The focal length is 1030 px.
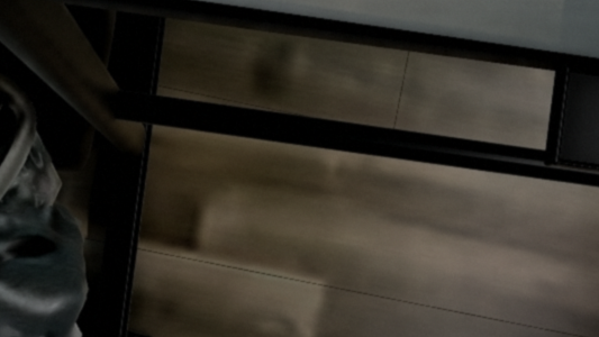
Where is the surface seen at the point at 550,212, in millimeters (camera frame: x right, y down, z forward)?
(309, 55, 1285)

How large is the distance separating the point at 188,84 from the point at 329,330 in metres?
0.345

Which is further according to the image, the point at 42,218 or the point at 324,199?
the point at 324,199

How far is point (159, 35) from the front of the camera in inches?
46.75

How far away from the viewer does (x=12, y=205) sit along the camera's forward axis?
97.5 centimetres

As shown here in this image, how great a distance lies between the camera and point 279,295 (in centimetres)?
125.1

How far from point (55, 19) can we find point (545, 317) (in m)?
0.896

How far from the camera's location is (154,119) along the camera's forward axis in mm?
853

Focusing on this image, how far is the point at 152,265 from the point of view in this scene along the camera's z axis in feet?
4.072

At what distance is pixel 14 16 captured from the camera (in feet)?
1.467

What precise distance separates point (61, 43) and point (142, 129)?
57.6 centimetres

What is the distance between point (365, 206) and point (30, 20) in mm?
827

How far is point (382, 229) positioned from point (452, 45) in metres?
0.847

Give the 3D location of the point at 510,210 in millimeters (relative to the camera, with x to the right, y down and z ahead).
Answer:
(260, 52, 1281)

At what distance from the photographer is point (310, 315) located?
49.33 inches

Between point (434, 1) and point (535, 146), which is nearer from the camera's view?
point (434, 1)

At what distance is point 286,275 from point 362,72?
0.267 m

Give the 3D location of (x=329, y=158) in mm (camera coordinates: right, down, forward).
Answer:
(37, -12, 1267)

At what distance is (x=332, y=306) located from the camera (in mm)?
1256

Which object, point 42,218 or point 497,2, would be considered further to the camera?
point 42,218

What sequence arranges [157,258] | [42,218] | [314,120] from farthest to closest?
1. [157,258]
2. [42,218]
3. [314,120]

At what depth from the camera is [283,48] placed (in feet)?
4.171

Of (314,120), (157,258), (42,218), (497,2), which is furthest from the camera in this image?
(157,258)
